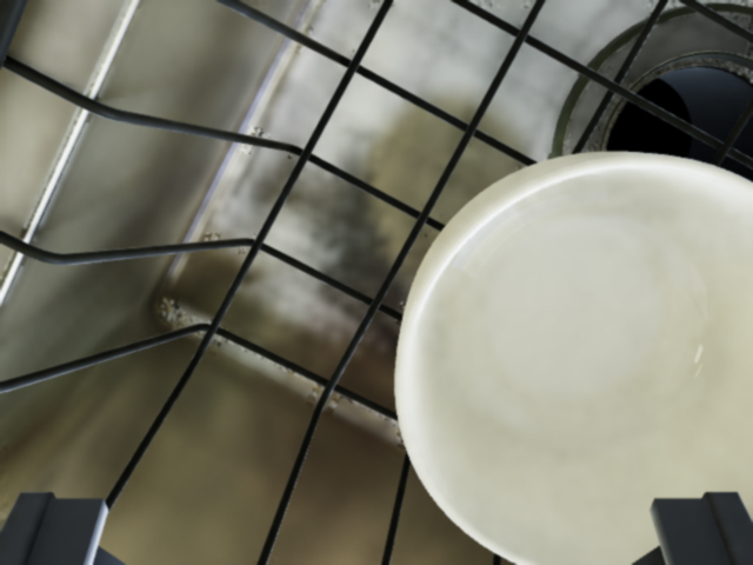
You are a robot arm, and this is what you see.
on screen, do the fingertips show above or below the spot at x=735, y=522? Above.
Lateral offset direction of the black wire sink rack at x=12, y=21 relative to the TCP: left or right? Left.
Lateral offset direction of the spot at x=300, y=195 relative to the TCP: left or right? Left.
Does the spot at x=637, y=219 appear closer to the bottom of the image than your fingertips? No.
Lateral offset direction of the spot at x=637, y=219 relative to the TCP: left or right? Right.
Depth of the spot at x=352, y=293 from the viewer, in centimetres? 22.8 centimetres.
